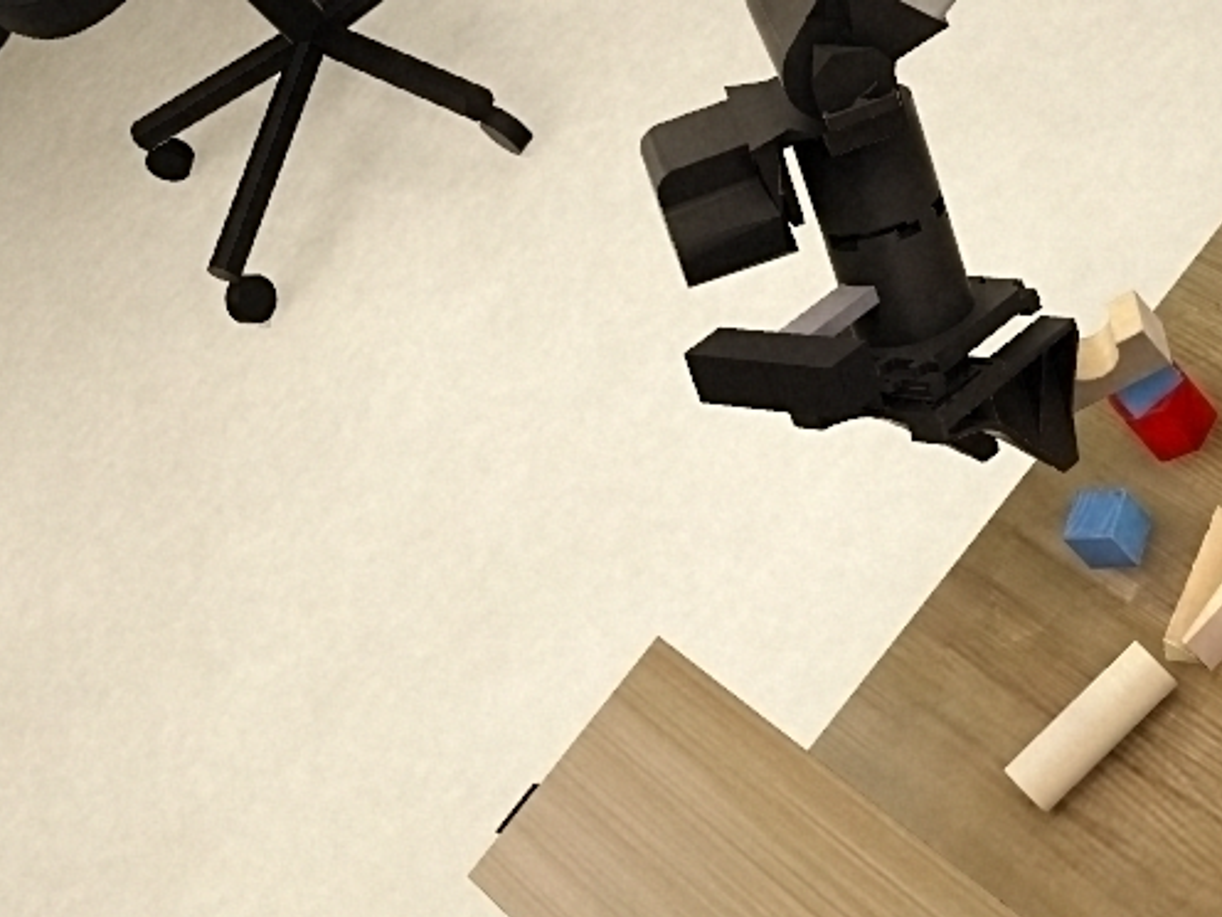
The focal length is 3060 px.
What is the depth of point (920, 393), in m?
1.343
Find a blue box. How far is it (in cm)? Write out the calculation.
Location: (1109, 543)
Opposite edges: (1064, 528), (1149, 528)
Apparent span = 1149 − 1064 = 85 px
True span ≈ 4.4 cm
Distance from the camera = focal length × true span / apparent span = 3060 × 4.4 / 85 = 158.4 cm
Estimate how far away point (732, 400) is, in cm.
134.4
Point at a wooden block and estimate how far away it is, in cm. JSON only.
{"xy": [1102, 353], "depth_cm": 150.5}
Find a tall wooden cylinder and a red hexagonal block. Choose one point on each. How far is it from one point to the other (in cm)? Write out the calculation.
Tall wooden cylinder: pixel (1060, 767), depth ≈ 146.3 cm
Red hexagonal block: pixel (1183, 412), depth ≈ 153.6 cm
Difference across the image ≈ 18.7 cm
Depth difference = 153.6 − 146.3 = 7.3 cm
Straight-line distance = √(difference across the image² + depth difference²) = √(18.7² + 7.3²) = 20.1 cm
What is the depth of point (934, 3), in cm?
126.5
